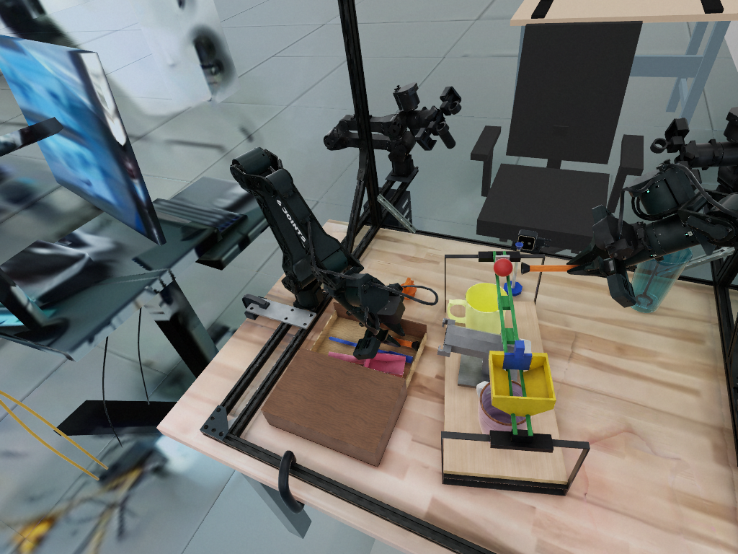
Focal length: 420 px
Judging by depth only, is the spot at (261,395) nearer to the viewer than the spot at (501,311)?
A. No B. Yes
Answer: A. No
Of the spot at (309,338) and the yellow container at (544,399), which one is farther from the camera?
A. the yellow container at (544,399) B. the spot at (309,338)
Answer: B. the spot at (309,338)
Is the spot at (248,329) located more distant from the camera compared to the spot at (703,462)?
A. Yes B. No
Answer: A. Yes
More than 60 in between the camera and the spot at (667,359)?
A. Yes B. No
Answer: B. No
Less than 20 in from the camera: is that where the spot at (305,499) is?
A. Yes B. No
Answer: B. No
Now find how far the yellow container at (544,399) is from the spot at (248,329).
A. 28.9 in B. 20.0 in
Answer: A. 28.9 in
Distance, the spot at (309,338) to the spot at (305,499)?
A. 14.4 in B. 30.7 in
Answer: A. 14.4 in
